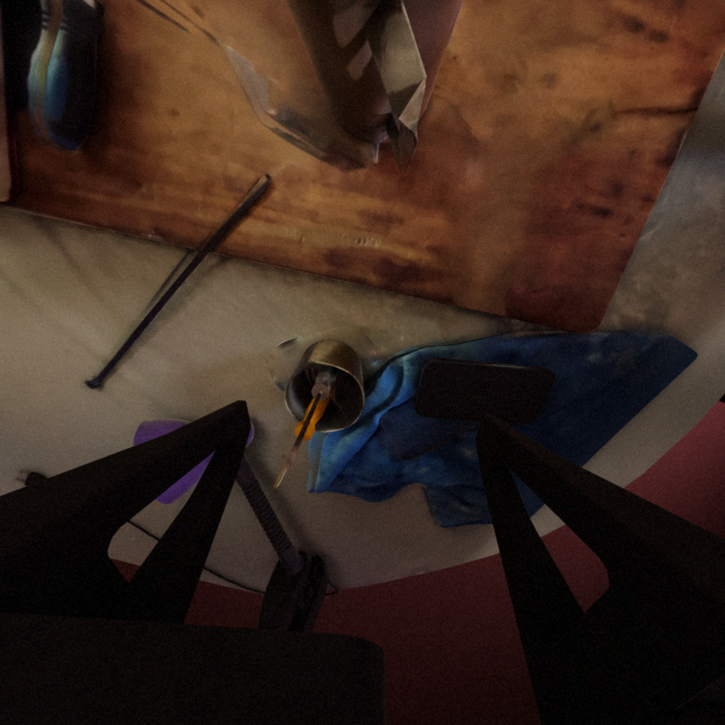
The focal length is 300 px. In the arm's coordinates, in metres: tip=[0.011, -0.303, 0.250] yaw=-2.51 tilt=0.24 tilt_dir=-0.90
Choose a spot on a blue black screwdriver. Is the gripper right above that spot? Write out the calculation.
Blue black screwdriver: pixel (72, 122)
Where the gripper would land: (370, 317)
Error right in the picture ≈ -0.281 m
Error up in the picture ≈ 0.172 m
Picture right, in the arm's axes = (cos(yaw), sin(yaw)) = (cos(-2.51), sin(-2.51)) = (-0.807, -0.590)
Picture up, in the arm's axes = (-sin(yaw), cos(yaw)) = (0.590, -0.807)
Move = error right × picture right + error up × picture up = -0.281 × (-0.807, -0.590) + 0.172 × (0.590, -0.807) = (0.328, 0.027) m
New position = tip + move = (0.011, -0.303) + (0.328, 0.027) = (0.339, -0.276) m
Distance to move = √(0.328² + 0.027²) = 0.329 m
Lined up (within 0.02 m)? 0.329 ≥ 0.02, so no
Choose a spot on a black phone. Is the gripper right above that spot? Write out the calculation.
Black phone: pixel (483, 391)
Where the gripper would land: (370, 317)
Error right in the picture ≈ 0.137 m
Error up in the picture ≈ -0.075 m
Picture right, in the arm's axes = (cos(yaw), sin(yaw)) = (cos(-2.51), sin(-2.51)) = (-0.807, -0.590)
Picture up, in the arm's axes = (-sin(yaw), cos(yaw)) = (0.590, -0.807)
Move = error right × picture right + error up × picture up = 0.137 × (-0.807, -0.590) + (-0.075) × (0.590, -0.807) = (-0.155, -0.020) m
New position = tip + move = (0.011, -0.303) + (-0.155, -0.020) = (-0.144, -0.323) m
Distance to move = √((-0.155)² + (-0.020)²) = 0.156 m
Lined up (within 0.02 m)? 0.156 ≥ 0.02, so no
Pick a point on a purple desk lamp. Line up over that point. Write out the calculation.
Purple desk lamp: pixel (292, 578)
Where the gripper would land: (370, 317)
Error right in the picture ≈ -0.090 m
Error up in the picture ≈ -0.359 m
Picture right, in the arm's axes = (cos(yaw), sin(yaw)) = (cos(-2.51), sin(-2.51)) = (-0.807, -0.590)
Picture up, in the arm's axes = (-sin(yaw), cos(yaw)) = (0.590, -0.807)
Move = error right × picture right + error up × picture up = -0.090 × (-0.807, -0.590) + (-0.359) × (0.590, -0.807) = (-0.139, 0.343) m
New position = tip + move = (0.011, -0.303) + (-0.139, 0.343) = (-0.128, 0.040) m
Distance to move = √((-0.139)² + 0.343²) = 0.370 m
Lined up already (within 0.02 m)? 0.370 ≥ 0.02, so no
